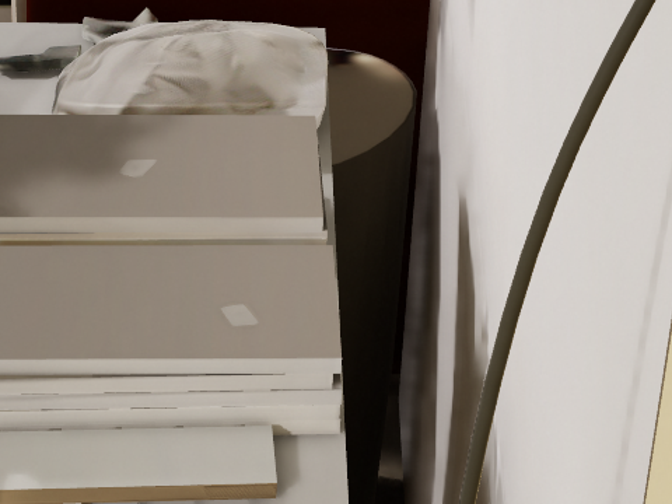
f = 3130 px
Relative to the camera, is the spot at (403, 216) nearer than the spot at (126, 322)?

nope

If you measured straight from the white panel at (128, 413) to the spot at (284, 126) with a ruler, what would you get? No need to be exact.

approximately 0.4 metres

Need to know if the spot at (527, 191) is further from the camera than the spot at (247, 93).

nope

please estimate depth for the white panel at (128, 413)
No need to be exact.

approximately 2.7 metres

Does the spot at (104, 395) sit beyond the 1 metre mark from the camera?

yep

What's the camera depth reading for the spot at (522, 9)? No need to be exact.

approximately 2.6 metres

Less than 6 metres between the lens and the spot at (284, 126)?

yep

